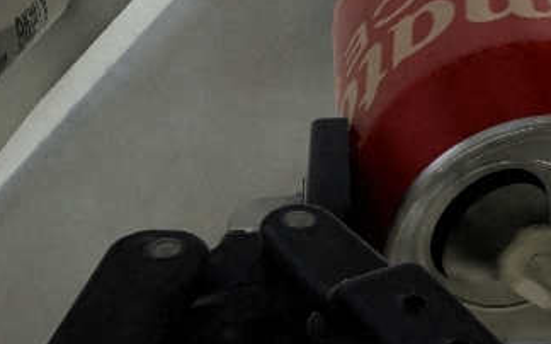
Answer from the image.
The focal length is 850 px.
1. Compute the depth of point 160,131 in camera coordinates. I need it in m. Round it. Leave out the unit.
0.29
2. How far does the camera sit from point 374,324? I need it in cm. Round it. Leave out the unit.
9
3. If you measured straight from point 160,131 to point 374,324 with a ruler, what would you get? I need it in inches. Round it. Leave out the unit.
8
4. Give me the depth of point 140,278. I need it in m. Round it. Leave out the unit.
0.11
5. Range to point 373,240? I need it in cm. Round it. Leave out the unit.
14
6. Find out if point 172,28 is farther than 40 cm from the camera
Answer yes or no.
no
